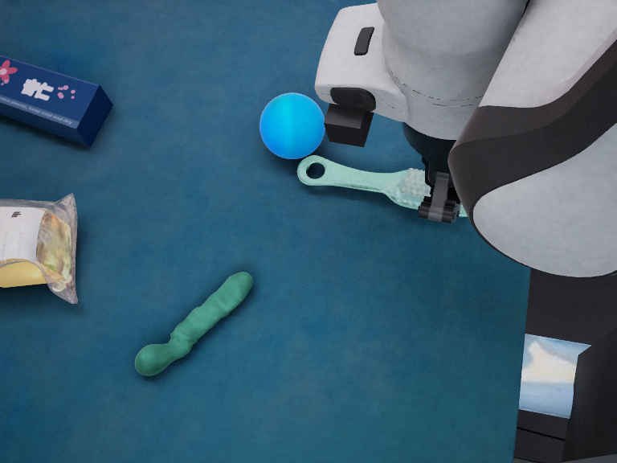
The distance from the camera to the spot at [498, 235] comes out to 280 mm.
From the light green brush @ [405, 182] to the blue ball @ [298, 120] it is 111 mm.
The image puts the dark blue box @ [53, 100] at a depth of 659 mm.
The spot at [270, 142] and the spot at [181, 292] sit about 161 mm from each other.
